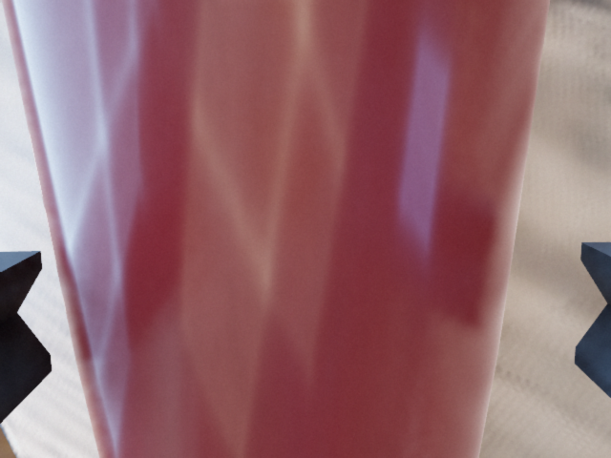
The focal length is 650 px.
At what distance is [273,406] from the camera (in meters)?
0.082

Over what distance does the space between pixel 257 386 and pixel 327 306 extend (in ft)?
0.045

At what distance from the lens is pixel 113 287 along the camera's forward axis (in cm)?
8.4

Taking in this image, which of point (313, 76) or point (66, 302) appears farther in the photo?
point (66, 302)

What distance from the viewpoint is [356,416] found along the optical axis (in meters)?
0.084

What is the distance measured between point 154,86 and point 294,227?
0.022 meters

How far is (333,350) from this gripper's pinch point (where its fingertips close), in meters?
0.036

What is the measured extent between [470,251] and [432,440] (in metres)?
0.028

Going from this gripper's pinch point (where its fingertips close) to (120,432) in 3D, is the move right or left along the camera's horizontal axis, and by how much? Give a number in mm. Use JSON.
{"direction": "left", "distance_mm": 27}

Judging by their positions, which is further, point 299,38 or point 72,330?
point 72,330

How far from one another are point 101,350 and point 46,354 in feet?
0.052

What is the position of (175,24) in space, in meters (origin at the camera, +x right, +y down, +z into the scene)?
(-0.014, -0.022, 0.069)

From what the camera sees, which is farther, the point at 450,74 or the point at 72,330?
the point at 72,330

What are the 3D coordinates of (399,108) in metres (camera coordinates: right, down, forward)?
(0.011, -0.014, 0.073)

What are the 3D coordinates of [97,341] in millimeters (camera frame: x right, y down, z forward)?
(-29, 15, 90)

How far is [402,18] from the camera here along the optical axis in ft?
0.231

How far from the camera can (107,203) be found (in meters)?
0.080

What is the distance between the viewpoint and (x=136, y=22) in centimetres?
7.0

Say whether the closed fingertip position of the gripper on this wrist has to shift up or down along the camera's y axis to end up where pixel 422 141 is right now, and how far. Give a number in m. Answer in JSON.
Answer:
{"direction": "up", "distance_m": 0.019}

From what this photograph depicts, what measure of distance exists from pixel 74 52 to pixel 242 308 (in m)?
0.036

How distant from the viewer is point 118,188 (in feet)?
0.256

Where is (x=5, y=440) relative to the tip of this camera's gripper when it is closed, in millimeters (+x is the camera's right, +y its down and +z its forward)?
(-209, 137, 336)

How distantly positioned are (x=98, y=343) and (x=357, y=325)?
3.7 centimetres

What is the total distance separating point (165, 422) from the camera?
0.086m

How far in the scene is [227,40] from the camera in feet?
0.225
